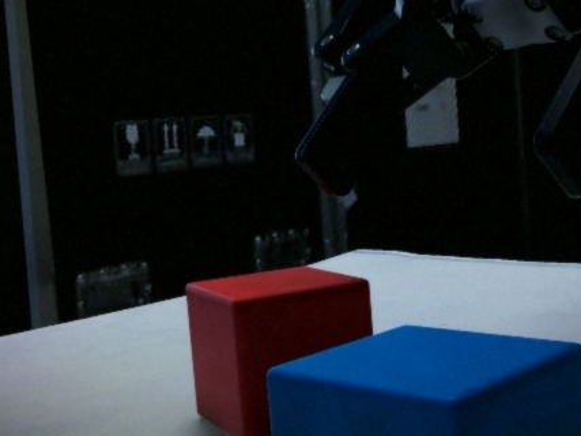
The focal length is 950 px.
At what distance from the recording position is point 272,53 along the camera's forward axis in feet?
6.481

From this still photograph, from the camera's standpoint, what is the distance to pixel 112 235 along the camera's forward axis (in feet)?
5.559

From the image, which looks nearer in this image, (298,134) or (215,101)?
(215,101)

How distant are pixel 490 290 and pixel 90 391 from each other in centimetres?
25.4

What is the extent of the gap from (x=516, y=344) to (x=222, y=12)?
1.735 m

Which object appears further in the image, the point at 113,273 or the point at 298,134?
the point at 298,134

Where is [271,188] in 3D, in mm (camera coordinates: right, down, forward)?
(-40, -61, 1974)

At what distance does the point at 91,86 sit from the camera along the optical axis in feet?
5.457

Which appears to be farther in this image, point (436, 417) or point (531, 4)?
point (531, 4)

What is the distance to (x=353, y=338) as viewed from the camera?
31.7 centimetres

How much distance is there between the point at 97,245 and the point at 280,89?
55.4 cm

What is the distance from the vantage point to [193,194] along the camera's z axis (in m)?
1.827

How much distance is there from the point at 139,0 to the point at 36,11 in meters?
0.217

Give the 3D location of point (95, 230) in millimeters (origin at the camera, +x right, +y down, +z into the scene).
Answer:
(-342, 23, 1670)

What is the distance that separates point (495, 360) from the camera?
0.636ft

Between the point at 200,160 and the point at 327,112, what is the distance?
155.3cm

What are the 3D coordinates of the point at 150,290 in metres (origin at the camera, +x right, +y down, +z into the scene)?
(-0.258, 0.134, 1.749)

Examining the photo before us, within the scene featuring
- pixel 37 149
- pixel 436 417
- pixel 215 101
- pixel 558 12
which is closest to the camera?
pixel 436 417

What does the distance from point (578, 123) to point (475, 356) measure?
6.3cm

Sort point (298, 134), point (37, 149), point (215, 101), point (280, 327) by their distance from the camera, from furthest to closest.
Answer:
1. point (298, 134)
2. point (215, 101)
3. point (37, 149)
4. point (280, 327)

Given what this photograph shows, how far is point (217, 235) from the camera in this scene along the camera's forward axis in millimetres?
1869

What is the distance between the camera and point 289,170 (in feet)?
6.597

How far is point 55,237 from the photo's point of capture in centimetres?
161.2
